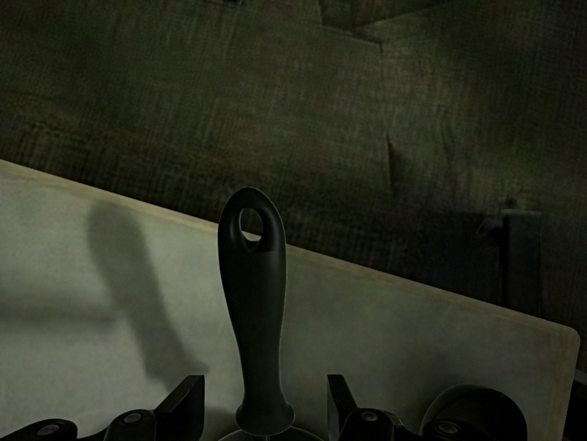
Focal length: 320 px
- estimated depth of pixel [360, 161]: 72 cm
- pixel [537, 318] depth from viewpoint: 25 cm
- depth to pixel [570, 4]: 76 cm
